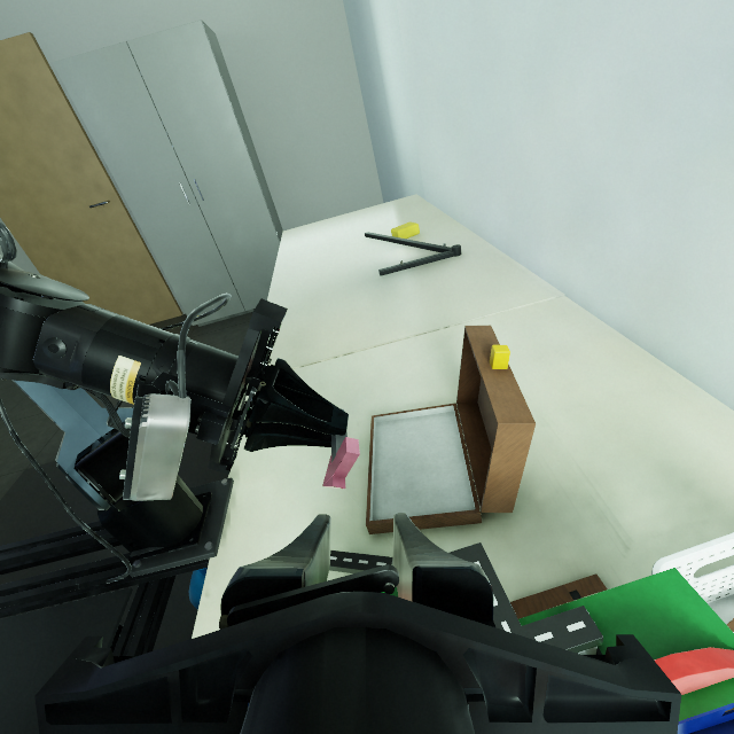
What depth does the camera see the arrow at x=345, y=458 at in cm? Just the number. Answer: 27.8
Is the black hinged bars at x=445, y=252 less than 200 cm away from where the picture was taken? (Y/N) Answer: Y
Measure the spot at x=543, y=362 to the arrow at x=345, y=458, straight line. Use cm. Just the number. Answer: 52.3
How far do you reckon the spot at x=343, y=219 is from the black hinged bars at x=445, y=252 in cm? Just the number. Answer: 91.0
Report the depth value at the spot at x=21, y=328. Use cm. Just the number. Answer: 25.3
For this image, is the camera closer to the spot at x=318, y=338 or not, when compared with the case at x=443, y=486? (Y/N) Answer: N
